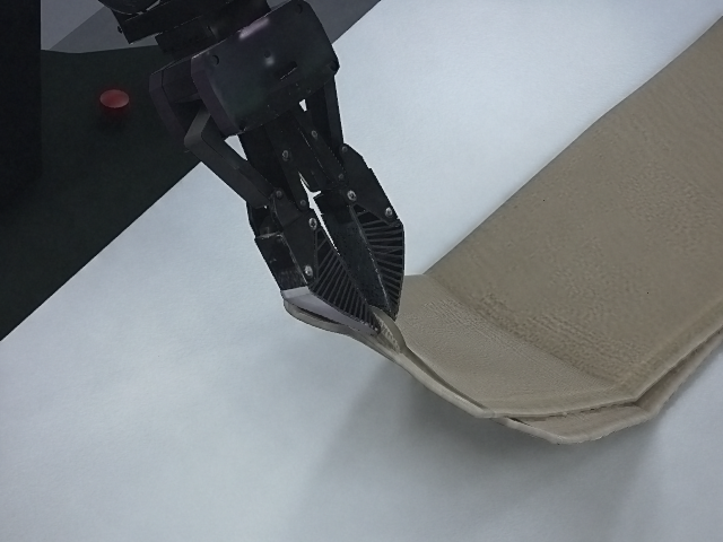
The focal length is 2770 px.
1. Is the spot at pixel (174, 145) further back in the scene than the spot at pixel (129, 496)?
yes
2. In the actual world, the spot at pixel (133, 264) is how far from the spot at pixel (174, 435)?
0.5 ft
3. What is the distance between the camera and the spot at pixel (133, 264)?
5.5 ft
4. Give an estimate of the distance between the spot at pixel (5, 334) and the spot at pixel (129, 496).
2.5 ft
5. Check whether the distance from the camera to the spot at pixel (121, 446) exceeds 2.9 ft.
yes
6. How far would I have to move to get from the spot at pixel (107, 395) to the spot at pixel (174, 145) in a straight line?
3.0 ft
